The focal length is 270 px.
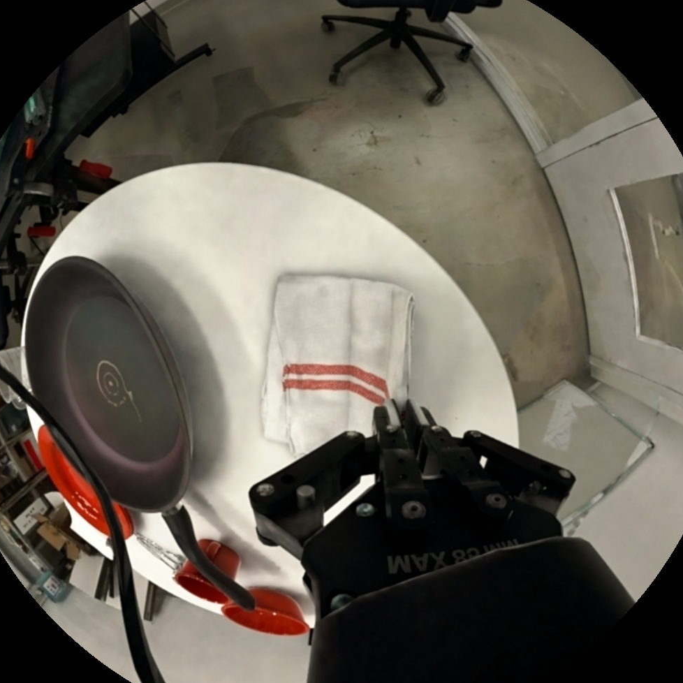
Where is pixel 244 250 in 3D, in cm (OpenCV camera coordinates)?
(-8.5, -8.1, 22.1)

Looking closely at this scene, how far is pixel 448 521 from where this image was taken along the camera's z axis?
0.065 m

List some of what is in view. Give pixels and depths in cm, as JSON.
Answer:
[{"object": "office chair", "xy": [431, 94], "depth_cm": 72.4}, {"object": "dark pan", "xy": [94, 366], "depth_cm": 24.4}]

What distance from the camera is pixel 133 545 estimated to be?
0.338 metres

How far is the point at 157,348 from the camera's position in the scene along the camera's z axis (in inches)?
7.09

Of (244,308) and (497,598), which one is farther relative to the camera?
(244,308)

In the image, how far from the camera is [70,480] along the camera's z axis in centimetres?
29.4

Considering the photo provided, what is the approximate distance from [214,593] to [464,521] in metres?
0.455

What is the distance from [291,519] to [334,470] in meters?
0.029

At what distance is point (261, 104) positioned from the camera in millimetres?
781

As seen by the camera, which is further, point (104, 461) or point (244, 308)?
point (104, 461)

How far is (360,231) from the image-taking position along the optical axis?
8.53 inches

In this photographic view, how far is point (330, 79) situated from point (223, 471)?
1.278 meters

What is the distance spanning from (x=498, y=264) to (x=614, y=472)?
0.907 meters

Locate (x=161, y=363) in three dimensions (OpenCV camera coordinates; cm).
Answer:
(-14.3, 1.7, 18.3)

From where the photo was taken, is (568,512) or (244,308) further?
(568,512)

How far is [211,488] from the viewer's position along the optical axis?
11.00 inches

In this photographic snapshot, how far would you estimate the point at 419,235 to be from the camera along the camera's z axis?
903 mm
